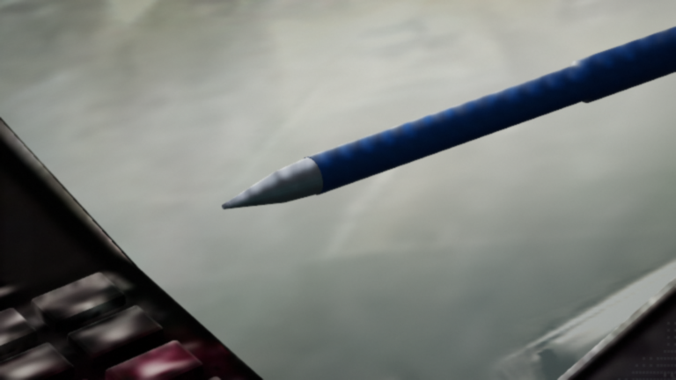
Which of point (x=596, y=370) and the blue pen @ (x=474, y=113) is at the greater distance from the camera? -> the blue pen @ (x=474, y=113)
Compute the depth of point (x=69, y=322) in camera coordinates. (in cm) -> 42.8 cm
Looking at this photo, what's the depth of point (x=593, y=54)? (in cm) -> 53.7 cm
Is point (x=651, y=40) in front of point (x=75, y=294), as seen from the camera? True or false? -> false
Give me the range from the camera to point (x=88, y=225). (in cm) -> 45.3 cm
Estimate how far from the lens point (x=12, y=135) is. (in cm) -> 46.9 cm
